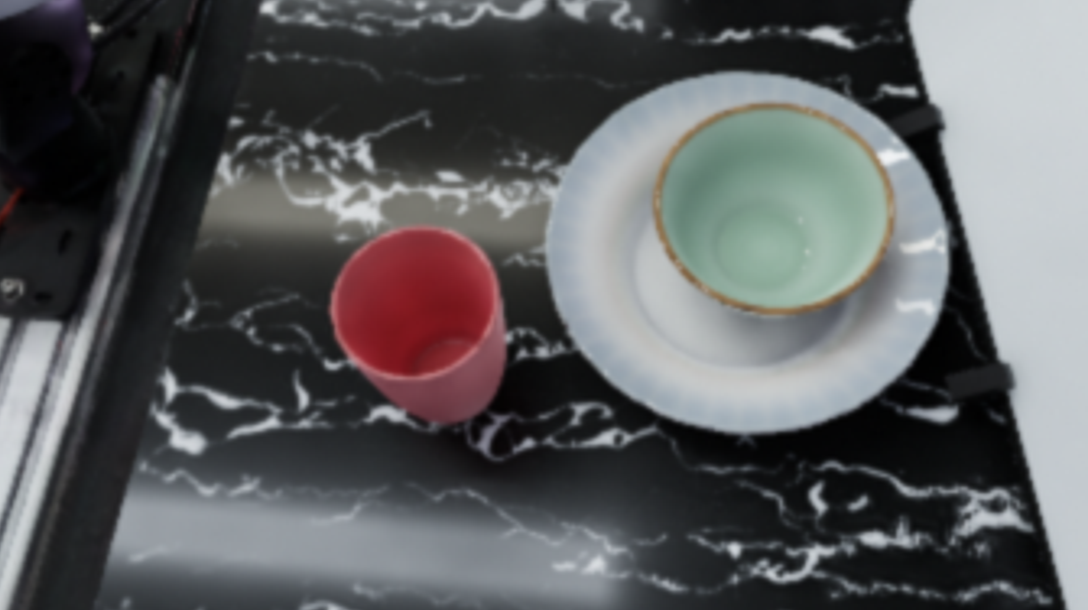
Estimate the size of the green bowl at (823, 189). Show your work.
True span ≈ 12.2 cm
Opposite edges: (652, 210), (896, 210)
Span in the image = 896 - 652 = 244 px
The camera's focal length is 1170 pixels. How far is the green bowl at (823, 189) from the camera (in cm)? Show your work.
Depth = focal length · true span / span in the image = 1170 · 12.2 / 244 = 58.5 cm
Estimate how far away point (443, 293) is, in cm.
61.1
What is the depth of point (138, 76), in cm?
71.1
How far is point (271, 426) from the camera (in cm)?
63.2
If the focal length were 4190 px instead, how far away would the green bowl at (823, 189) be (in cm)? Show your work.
Depth = focal length · true span / span in the image = 4190 · 12.2 / 244 = 209.5 cm
